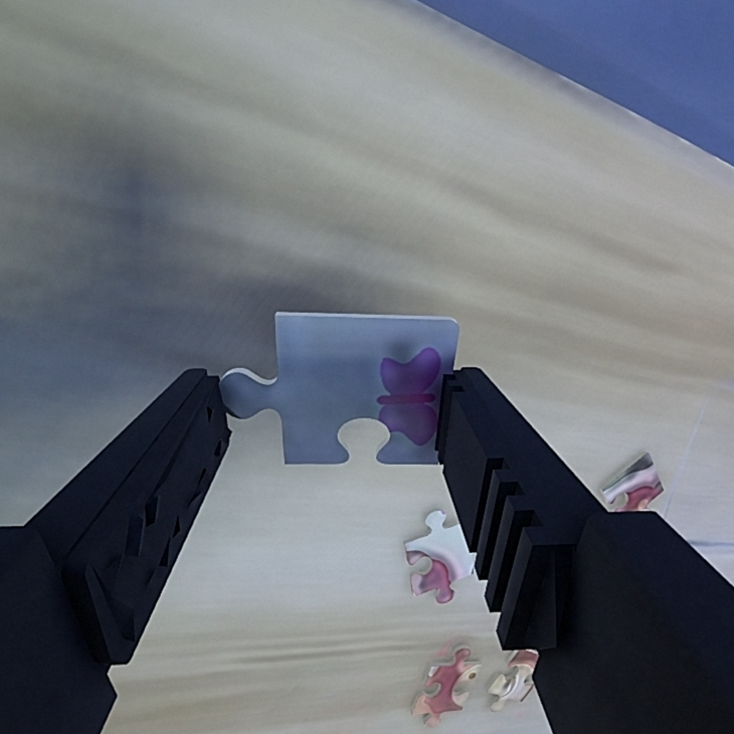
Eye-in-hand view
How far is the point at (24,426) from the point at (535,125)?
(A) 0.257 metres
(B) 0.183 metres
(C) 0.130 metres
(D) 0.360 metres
B
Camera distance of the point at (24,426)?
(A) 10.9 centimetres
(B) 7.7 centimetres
A
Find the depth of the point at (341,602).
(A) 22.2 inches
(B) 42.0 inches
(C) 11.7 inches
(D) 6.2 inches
D
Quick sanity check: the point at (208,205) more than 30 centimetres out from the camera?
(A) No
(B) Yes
A
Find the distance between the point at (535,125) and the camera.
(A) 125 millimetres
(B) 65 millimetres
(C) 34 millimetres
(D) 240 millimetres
A
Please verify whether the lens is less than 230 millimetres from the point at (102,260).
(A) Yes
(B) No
A
